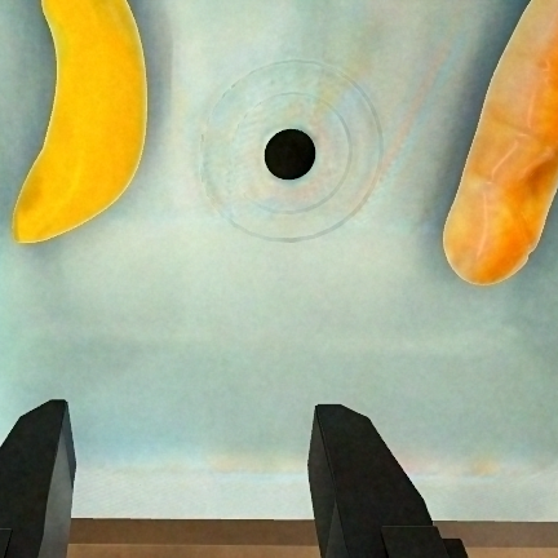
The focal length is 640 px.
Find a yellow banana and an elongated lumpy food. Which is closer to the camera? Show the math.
Yellow banana: at (97, 122), depth ≈ 17.9 cm
Elongated lumpy food: at (492, 217), depth ≈ 19.9 cm
Comparison: 17.9 < 19.9
Closer to the camera: yellow banana
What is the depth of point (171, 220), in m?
0.225
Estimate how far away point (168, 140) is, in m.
0.212
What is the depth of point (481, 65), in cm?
20.3
